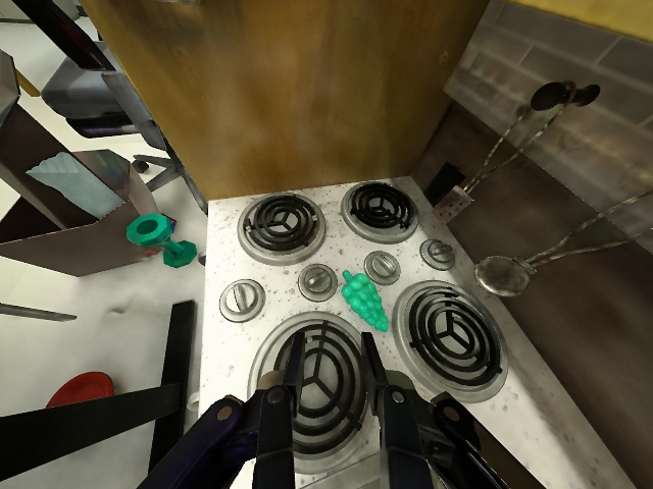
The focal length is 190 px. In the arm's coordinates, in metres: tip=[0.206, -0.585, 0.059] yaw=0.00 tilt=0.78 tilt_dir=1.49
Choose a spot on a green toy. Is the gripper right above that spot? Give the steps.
Green toy: pixel (354, 295)
Spot straight below the gripper: (323, 348)
Offset right in the image ~ 0.034 m
Offset up in the image ~ 0.054 m
Image right, in the arm's axes = (cos(yaw), sin(yaw)) = (cos(0.00), sin(0.00)) = (1.000, 0.000)
Image up, in the arm's axes = (-sin(yaw), cos(yaw)) = (0.000, 1.000)
Move = offset right * image right + offset up * image up = 0.034 * (1.000, 0.000) + 0.054 * (0.000, 1.000) = (0.034, 0.054) m
Goal = tip + move = (0.206, -0.585) + (0.034, 0.054) = (0.240, -0.531) m
Distance to move = sqrt(0.034**2 + 0.054**2) = 0.064 m
Lined up (within 0.02 m)? 0.064 >= 0.02, so no
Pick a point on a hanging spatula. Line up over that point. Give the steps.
Hanging spatula: pixel (458, 198)
Spot straight below the gripper: (323, 348)
Offset right in the image ~ 0.158 m
Offset up in the image ~ 0.160 m
Image right, in the arm's axes = (cos(yaw), sin(yaw)) = (cos(0.00), sin(0.00)) = (1.000, 0.000)
Image up, in the arm's axes = (-sin(yaw), cos(yaw)) = (0.000, 1.000)
Move = offset right * image right + offset up * image up = 0.158 * (1.000, 0.000) + 0.160 * (0.000, 1.000) = (0.158, 0.160) m
Goal = tip + move = (0.206, -0.585) + (0.158, 0.160) = (0.364, -0.425) m
Distance to move = sqrt(0.158**2 + 0.160**2) = 0.225 m
Lined up before the move (within 0.02 m)? 0.225 >= 0.02, so no
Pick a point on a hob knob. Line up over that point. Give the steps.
Hob knob: pixel (239, 300)
Spot straight below the gripper: (323, 348)
Offset right in the image ~ -0.097 m
Offset up in the image ~ 0.048 m
Image right, in the arm's axes = (cos(yaw), sin(yaw)) = (cos(0.00), sin(0.00)) = (1.000, 0.000)
Image up, in the arm's axes = (-sin(yaw), cos(yaw)) = (0.000, 1.000)
Move = offset right * image right + offset up * image up = -0.097 * (1.000, 0.000) + 0.048 * (0.000, 1.000) = (-0.097, 0.048) m
Goal = tip + move = (0.206, -0.585) + (-0.097, 0.048) = (0.109, -0.537) m
Distance to move = sqrt((-0.097)**2 + 0.048**2) = 0.108 m
Lined up before the move (within 0.02 m)? 0.108 >= 0.02, so no
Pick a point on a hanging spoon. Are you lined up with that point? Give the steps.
Hanging spoon: pixel (505, 277)
Spot straight below the gripper: (323, 348)
Offset right in the image ~ 0.189 m
Offset up in the image ~ 0.066 m
Image right, in the arm's axes = (cos(yaw), sin(yaw)) = (cos(0.00), sin(0.00)) = (1.000, 0.000)
Image up, in the arm's axes = (-sin(yaw), cos(yaw)) = (0.000, 1.000)
Move = offset right * image right + offset up * image up = 0.189 * (1.000, 0.000) + 0.066 * (0.000, 1.000) = (0.189, 0.066) m
Goal = tip + move = (0.206, -0.585) + (0.189, 0.066) = (0.395, -0.519) m
Distance to move = sqrt(0.189**2 + 0.066**2) = 0.200 m
Lined up (within 0.02 m)? 0.200 >= 0.02, so no
